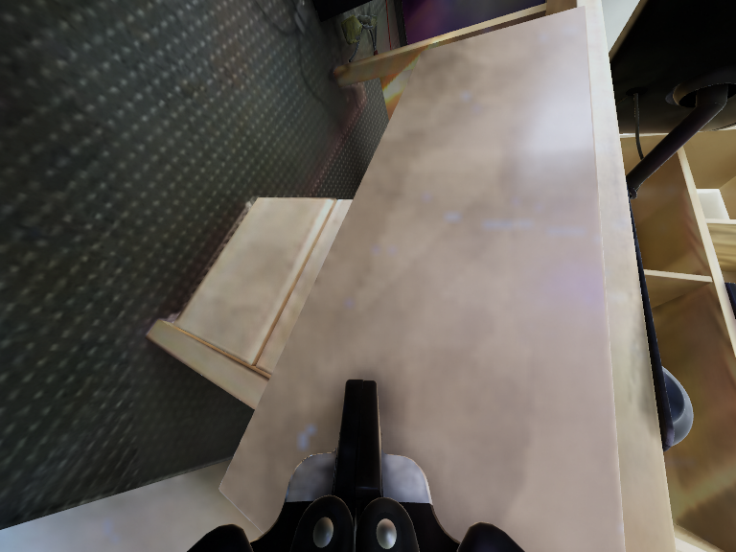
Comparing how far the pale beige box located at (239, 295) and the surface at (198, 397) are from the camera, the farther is the surface at (198, 397).
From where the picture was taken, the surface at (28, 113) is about 337 mm away.
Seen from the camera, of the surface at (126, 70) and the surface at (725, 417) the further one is the surface at (725, 417).
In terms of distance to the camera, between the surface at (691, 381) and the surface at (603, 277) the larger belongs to the surface at (691, 381).
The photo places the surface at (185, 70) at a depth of 494 mm.
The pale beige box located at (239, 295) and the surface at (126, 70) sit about 486 mm from each other.
